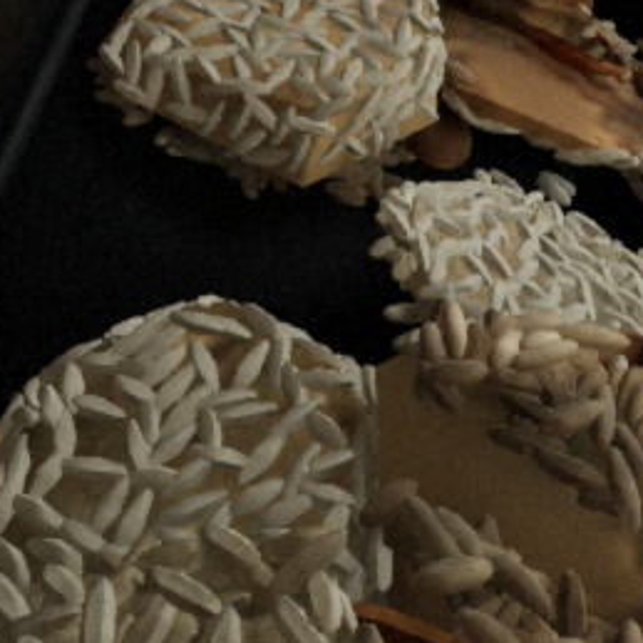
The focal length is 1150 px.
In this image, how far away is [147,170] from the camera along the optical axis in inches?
5.27

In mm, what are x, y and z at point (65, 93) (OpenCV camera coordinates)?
(-31, -27, 136)

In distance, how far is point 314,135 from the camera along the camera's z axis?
131 millimetres

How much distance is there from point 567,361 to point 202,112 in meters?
0.054

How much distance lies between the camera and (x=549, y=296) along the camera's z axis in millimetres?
123

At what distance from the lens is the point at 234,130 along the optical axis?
0.432ft

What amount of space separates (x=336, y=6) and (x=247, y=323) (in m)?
0.052

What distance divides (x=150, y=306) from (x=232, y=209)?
1.7 cm

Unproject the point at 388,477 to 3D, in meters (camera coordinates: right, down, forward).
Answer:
(0.006, 0.013, 0.096)

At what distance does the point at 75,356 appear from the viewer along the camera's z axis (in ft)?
0.350

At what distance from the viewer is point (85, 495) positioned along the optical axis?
100 mm

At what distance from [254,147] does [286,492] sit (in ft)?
0.163

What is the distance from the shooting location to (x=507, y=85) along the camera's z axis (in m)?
0.145

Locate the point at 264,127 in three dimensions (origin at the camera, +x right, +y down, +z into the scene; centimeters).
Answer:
(-0.7, -2.3, 13.2)

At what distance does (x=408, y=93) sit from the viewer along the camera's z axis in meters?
0.135

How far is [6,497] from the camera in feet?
0.327
